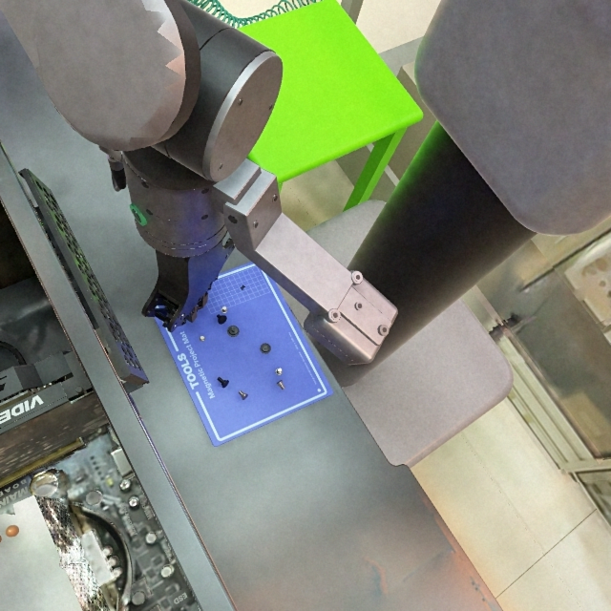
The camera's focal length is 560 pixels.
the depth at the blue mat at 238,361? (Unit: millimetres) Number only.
485
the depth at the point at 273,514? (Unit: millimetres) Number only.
449
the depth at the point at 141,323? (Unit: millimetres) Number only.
483
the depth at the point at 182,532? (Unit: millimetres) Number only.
263
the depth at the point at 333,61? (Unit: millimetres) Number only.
1024
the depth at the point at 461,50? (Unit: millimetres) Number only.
345
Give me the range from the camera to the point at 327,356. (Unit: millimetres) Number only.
867
